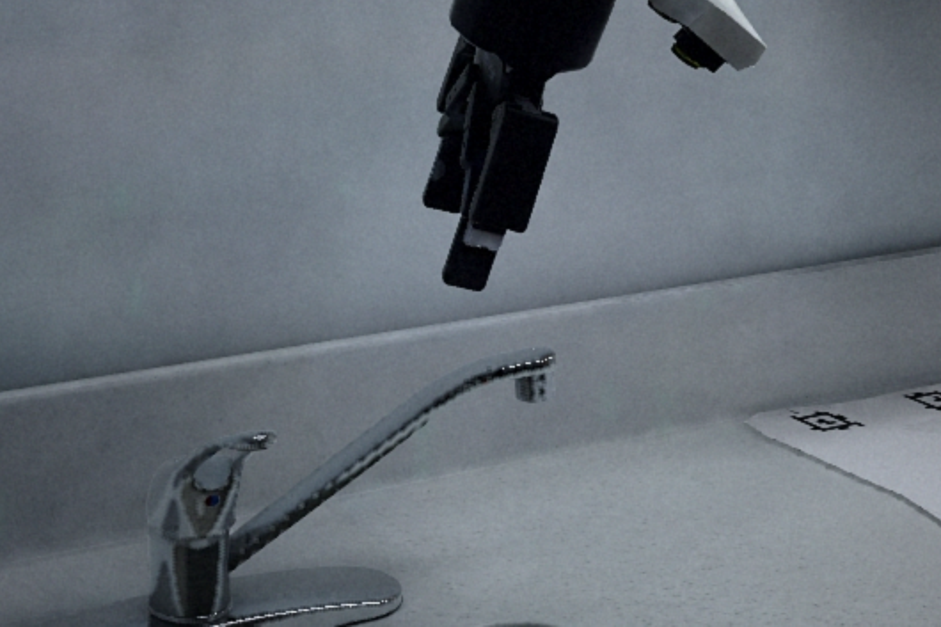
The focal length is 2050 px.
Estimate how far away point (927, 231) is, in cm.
153.6
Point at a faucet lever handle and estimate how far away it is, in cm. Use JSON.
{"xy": [174, 508], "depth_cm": 104.7}
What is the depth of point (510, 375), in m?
1.11
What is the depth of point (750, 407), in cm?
146.4
